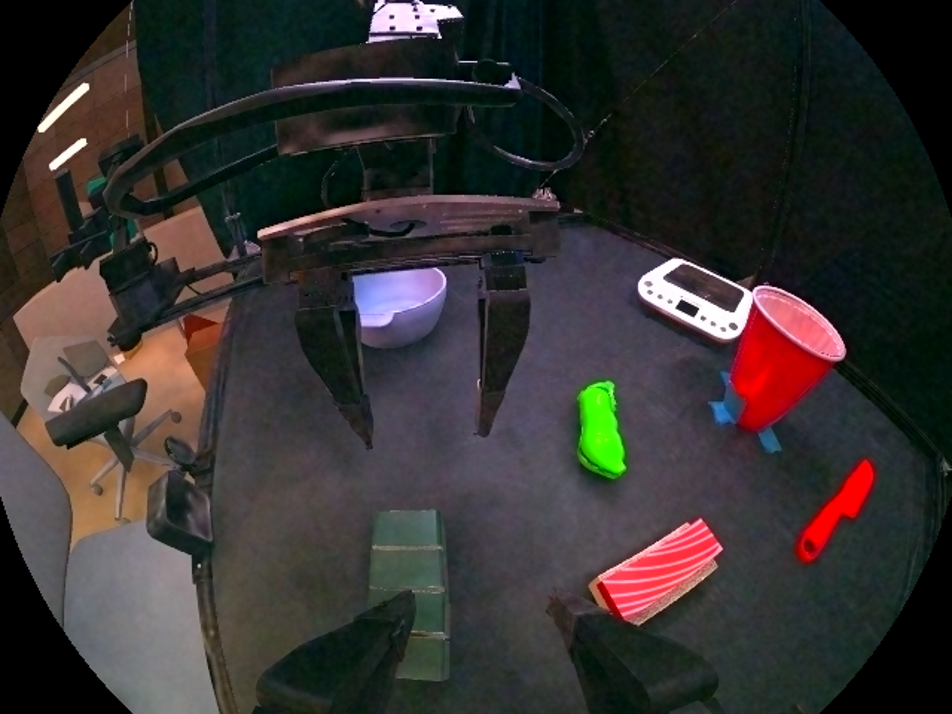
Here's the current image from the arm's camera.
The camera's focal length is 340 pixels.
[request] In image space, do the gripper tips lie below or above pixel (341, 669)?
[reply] Above
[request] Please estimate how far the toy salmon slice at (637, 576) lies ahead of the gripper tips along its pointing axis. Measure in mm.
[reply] 21 millimetres
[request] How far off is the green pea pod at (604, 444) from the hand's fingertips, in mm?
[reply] 129 millimetres
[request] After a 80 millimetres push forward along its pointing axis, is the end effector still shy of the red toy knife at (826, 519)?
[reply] No
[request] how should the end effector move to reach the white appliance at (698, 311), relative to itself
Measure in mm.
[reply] Right 270 millimetres / up 132 millimetres / forward 251 millimetres
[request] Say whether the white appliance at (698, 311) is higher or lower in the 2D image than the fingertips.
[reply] Higher
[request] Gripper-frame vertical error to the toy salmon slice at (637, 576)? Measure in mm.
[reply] Down 18 millimetres
